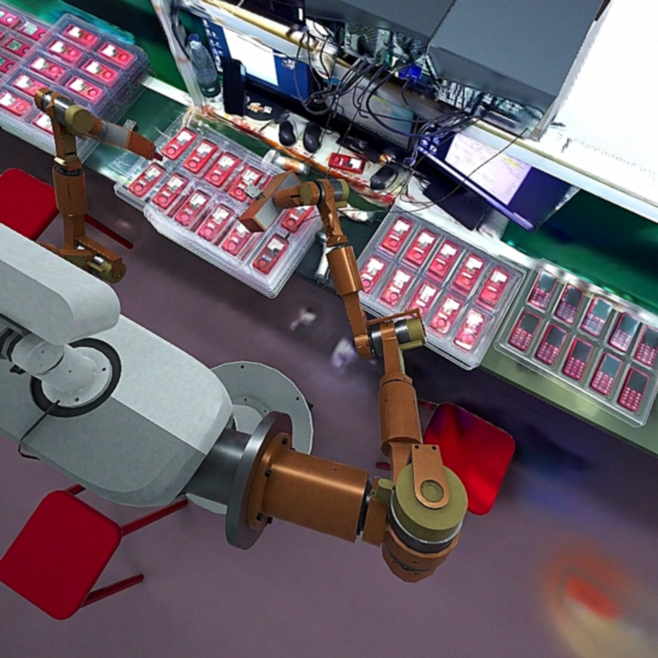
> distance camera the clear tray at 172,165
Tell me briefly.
I'd say 104.8 centimetres.
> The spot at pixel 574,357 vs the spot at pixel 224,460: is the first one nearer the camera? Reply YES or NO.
NO
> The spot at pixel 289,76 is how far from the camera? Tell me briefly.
It's 107.3 centimetres away.
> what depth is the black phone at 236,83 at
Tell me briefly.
Roughly 114.3 centimetres from the viewpoint.
